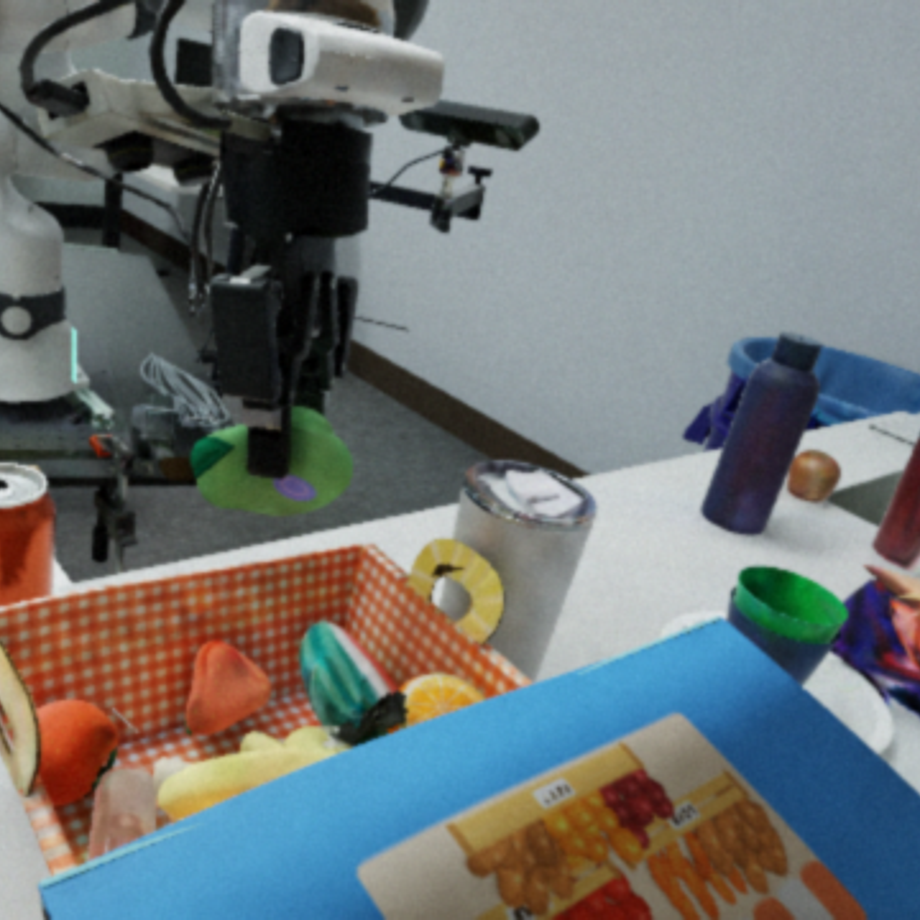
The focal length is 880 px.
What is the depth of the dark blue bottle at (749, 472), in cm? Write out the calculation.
Actual size ≈ 19.1 cm
Edge pixels: (726, 531), (791, 368)
Size in the image = √((791 - 726)² + (531 - 368)²) = 175 px
Distance = focal length × actual size / size in the image = 880 × 19.1 / 175 = 96.0 cm
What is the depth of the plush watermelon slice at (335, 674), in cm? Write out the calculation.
Actual size ≈ 4.5 cm
Edge pixels: (309, 699), (363, 649)
Size in the image = √((363 - 309)² + (699 - 649)²) = 74 px
Distance = focal length × actual size / size in the image = 880 × 4.5 / 74 = 53.5 cm
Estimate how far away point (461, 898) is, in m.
0.227
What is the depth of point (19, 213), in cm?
107.2
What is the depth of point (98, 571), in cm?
219.6
